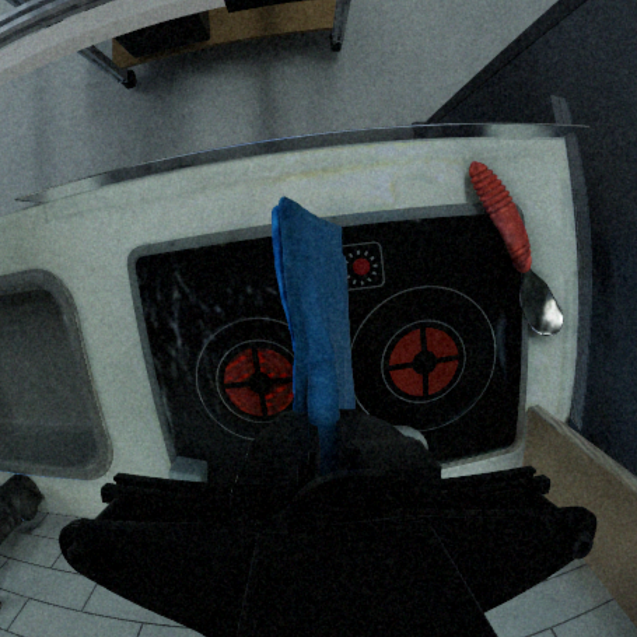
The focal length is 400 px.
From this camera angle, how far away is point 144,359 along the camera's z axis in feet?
0.868

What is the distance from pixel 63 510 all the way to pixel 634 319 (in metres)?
0.599

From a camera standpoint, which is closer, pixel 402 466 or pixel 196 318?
pixel 402 466

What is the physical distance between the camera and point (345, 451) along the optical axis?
0.290ft

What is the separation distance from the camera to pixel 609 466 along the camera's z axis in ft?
0.613

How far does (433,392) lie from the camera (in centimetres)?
27.4

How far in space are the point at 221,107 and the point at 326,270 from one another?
730 mm

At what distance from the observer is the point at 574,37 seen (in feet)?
0.805

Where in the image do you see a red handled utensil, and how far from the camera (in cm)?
[543,321], 26.4 cm

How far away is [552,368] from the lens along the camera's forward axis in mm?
279

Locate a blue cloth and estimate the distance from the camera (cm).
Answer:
[304,305], 12.2 cm

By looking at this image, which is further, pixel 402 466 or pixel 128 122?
pixel 128 122

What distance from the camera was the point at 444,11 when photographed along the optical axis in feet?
2.207

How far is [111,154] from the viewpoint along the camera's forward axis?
2.371ft

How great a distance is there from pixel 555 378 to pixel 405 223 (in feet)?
0.580

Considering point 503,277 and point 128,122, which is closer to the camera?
point 503,277

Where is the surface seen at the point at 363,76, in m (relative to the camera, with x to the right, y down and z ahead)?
(0.096, -0.490, 0.706)

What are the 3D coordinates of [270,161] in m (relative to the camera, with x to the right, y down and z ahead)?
(-0.030, -0.101, 0.243)

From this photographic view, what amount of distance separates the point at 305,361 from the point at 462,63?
868 mm
